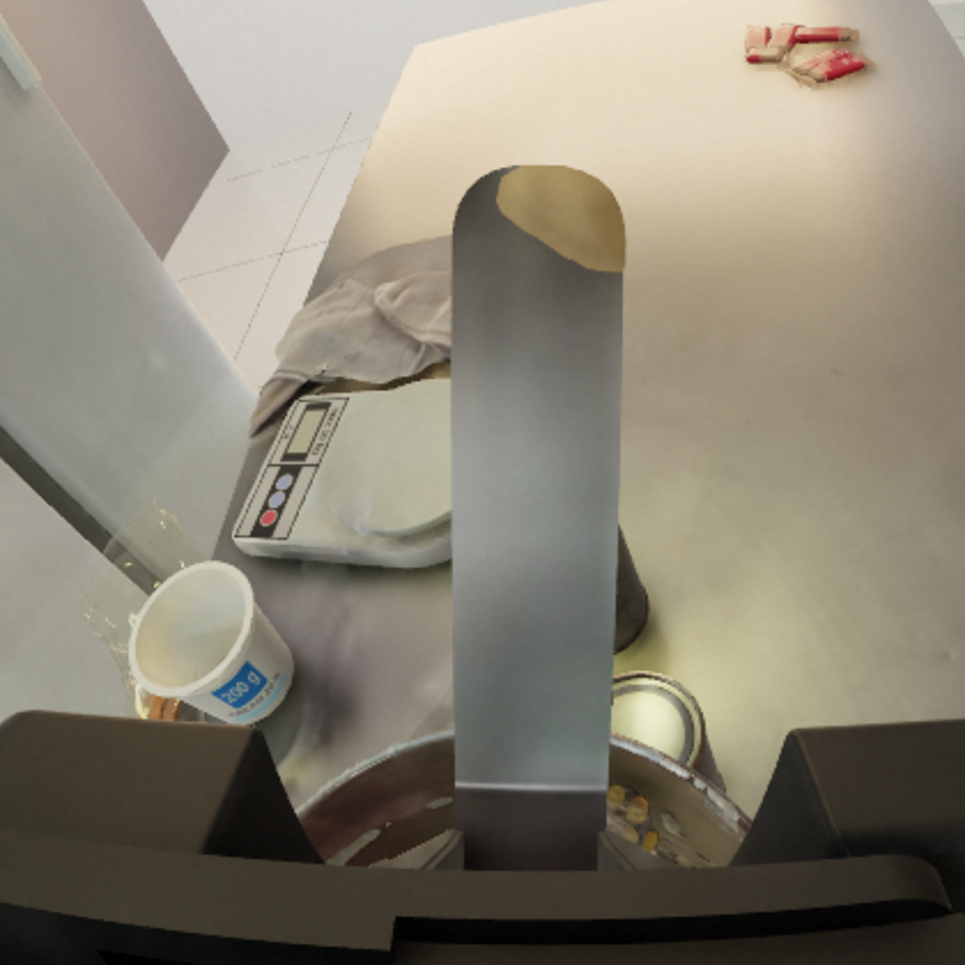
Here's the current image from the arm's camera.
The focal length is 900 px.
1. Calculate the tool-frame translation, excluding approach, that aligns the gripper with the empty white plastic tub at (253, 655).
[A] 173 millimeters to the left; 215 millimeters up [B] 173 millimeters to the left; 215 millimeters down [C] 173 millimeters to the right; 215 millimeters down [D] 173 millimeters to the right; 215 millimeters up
[B]
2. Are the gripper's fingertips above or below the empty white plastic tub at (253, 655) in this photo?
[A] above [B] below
[B]
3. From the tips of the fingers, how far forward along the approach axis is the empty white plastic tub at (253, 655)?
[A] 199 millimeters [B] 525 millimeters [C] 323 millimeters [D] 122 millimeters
[C]
